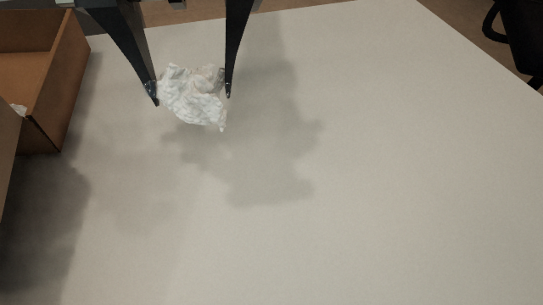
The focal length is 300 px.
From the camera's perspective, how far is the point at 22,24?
37.8 centimetres

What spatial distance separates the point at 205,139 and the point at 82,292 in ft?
0.596

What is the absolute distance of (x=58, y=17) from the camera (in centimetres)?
37.9

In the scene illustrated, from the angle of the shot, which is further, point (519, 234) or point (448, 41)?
point (448, 41)

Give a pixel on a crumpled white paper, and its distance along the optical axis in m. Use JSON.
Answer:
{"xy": [189, 104], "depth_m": 0.237}

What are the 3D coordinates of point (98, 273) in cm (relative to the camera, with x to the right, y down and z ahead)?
(-14.5, 10.1, 24.8)

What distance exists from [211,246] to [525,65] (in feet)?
4.014

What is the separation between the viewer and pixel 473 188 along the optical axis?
12.85 inches

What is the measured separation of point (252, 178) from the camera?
0.315m

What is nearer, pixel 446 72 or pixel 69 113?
pixel 69 113

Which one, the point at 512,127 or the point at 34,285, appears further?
the point at 512,127

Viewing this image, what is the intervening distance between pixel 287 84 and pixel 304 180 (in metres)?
0.157

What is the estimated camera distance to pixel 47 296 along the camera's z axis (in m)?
0.235

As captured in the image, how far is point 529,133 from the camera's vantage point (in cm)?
38.5

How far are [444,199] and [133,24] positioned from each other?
0.338 meters

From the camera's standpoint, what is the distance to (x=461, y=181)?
33.1 centimetres

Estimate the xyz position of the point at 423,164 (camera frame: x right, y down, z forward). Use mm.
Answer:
(175, 14, 342)

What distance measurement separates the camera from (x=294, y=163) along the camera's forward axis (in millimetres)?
331
